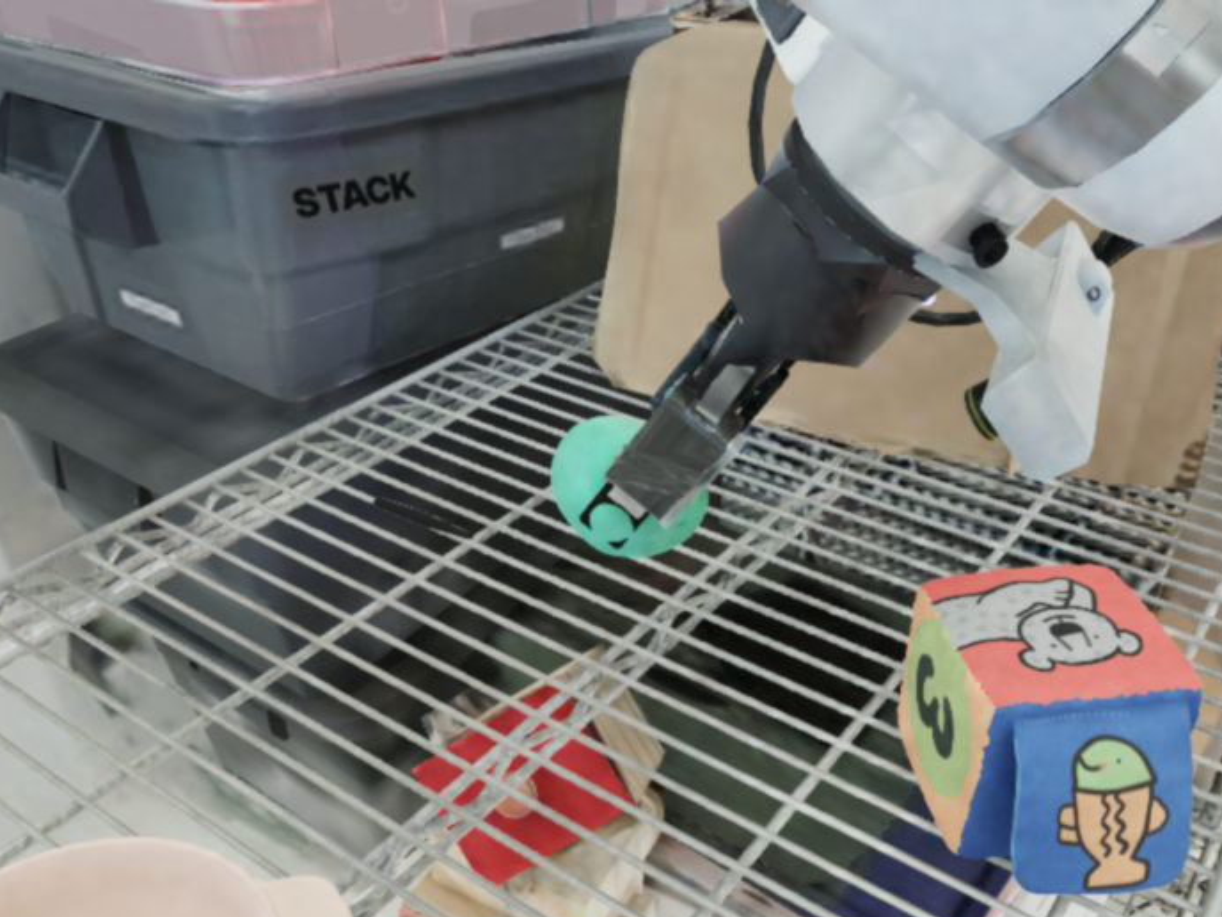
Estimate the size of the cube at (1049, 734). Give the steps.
Real size ~ 12.3 cm
Endpoints: (1049, 565), (1049, 893)
Apparent size = 893 - 565 = 328 px
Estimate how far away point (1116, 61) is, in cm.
22.6
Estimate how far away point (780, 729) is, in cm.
97.6
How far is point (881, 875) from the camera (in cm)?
85.9
